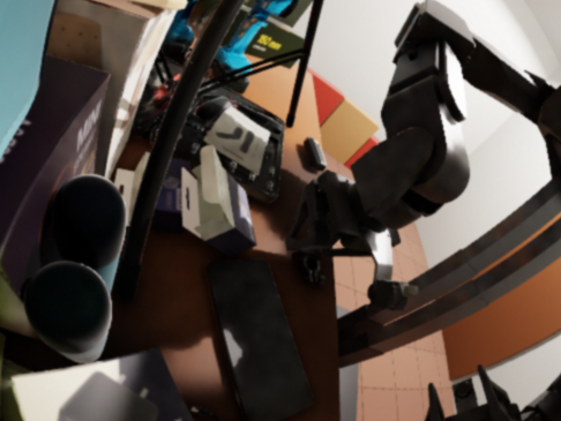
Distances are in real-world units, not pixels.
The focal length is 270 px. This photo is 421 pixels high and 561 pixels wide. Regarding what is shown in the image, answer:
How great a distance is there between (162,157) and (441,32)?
34.4 cm

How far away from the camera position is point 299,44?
83.4 cm

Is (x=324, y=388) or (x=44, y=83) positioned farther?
(x=324, y=388)

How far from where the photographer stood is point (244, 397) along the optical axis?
7.55 inches

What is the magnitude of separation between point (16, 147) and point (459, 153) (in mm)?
288

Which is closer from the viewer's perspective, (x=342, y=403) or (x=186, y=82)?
(x=186, y=82)

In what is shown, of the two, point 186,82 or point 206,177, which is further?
point 206,177

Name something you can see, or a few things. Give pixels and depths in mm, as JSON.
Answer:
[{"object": "black clamp mount", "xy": [305, 254], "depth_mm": 334}, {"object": "black ring light stand", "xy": [225, 16], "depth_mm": 146}, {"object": "small open box", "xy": [211, 201], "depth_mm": 213}, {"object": "black flat slab", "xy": [234, 285], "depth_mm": 260}]

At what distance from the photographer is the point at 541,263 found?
0.37 metres

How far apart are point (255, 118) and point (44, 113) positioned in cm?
40.0

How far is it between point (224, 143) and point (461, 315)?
620 millimetres

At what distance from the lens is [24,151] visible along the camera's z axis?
76 millimetres

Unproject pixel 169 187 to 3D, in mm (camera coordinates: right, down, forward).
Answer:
(-110, -23, 253)

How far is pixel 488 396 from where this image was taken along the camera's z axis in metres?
0.12

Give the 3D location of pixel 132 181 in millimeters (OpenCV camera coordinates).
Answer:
(-163, -32, 269)

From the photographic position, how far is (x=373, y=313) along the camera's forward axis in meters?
0.71

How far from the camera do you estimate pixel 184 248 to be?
0.26 metres

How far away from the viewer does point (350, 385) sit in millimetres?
936
